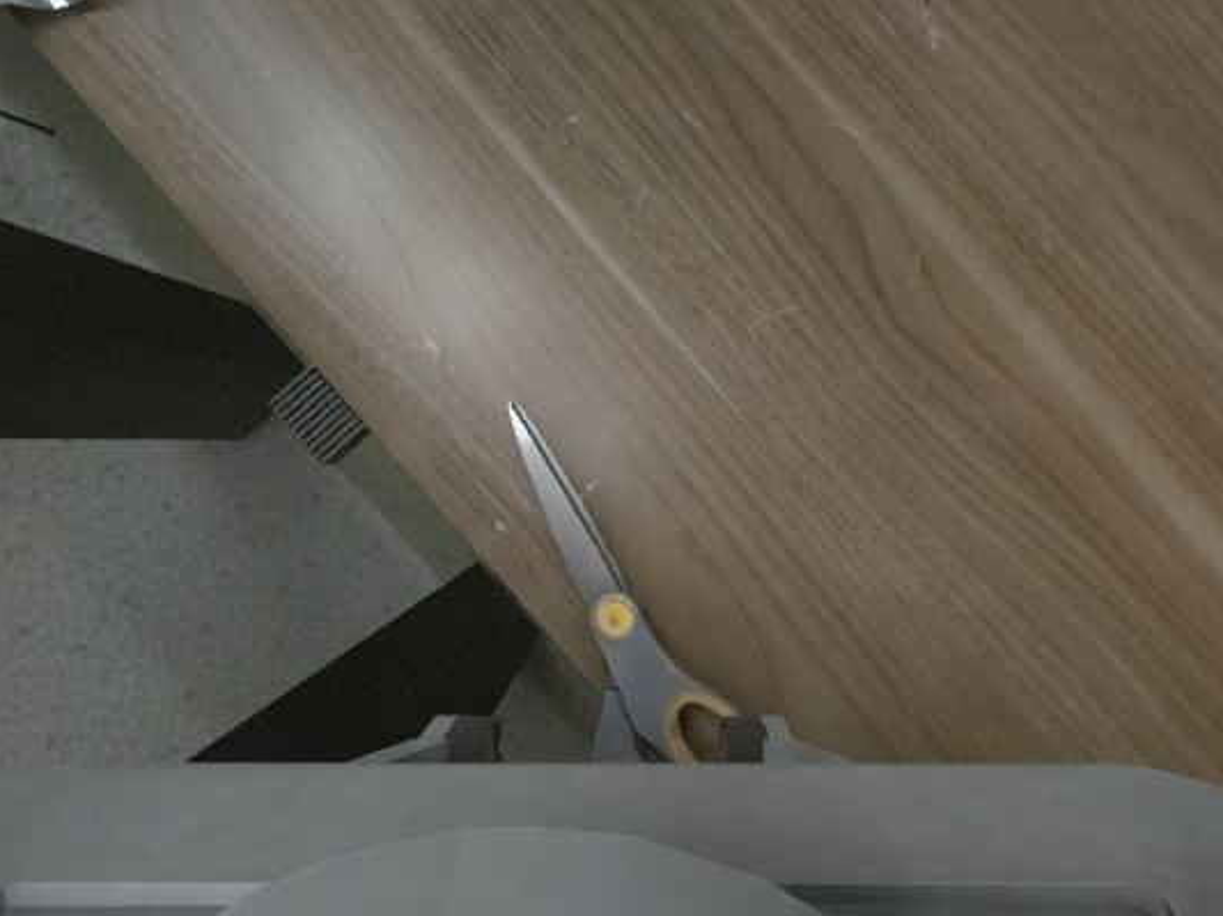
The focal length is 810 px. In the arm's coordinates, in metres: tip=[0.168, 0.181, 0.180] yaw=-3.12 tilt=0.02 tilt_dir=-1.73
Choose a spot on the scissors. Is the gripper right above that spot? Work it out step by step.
Scissors: at (650, 696)
Where the gripper would land: (627, 625)
Error right in the image ~ 0.009 m
Error up in the image ~ -0.028 m
Image right, in the arm's axes = (cos(yaw), sin(yaw)) = (cos(-3.12), sin(-3.12)) = (-1.000, -0.022)
Image up, in the arm's axes = (-sin(yaw), cos(yaw)) = (0.022, -1.000)
Move = error right * image right + error up * image up = 0.009 * (-1.000, -0.022) + (-0.028) * (0.022, -1.000) = (-0.010, 0.028) m
Goal = tip + move = (0.168, 0.181) + (-0.010, 0.028) = (0.158, 0.209) m
Length of the move = sqrt((-0.010)**2 + 0.028**2) = 0.030 m
Lined up (within 0.02 m)? 0.030 >= 0.02, so no
